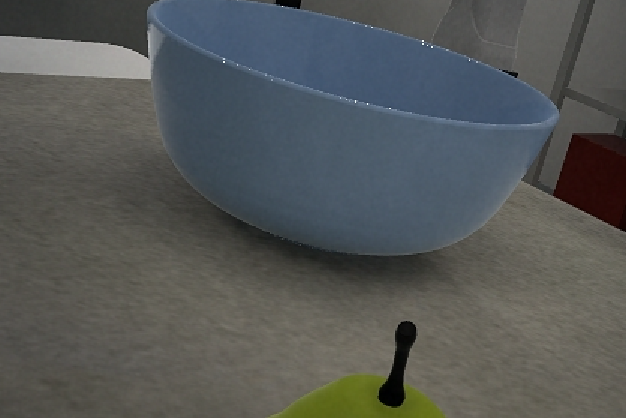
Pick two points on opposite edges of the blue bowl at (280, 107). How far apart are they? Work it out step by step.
True size ≈ 16.6 cm
Edges: (152, 89), (519, 181)
Size in the image = √((519 - 152)² + (181 - 89)²) = 378 px
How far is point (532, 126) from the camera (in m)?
0.448
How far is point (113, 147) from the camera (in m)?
0.545
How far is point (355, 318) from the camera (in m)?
0.422
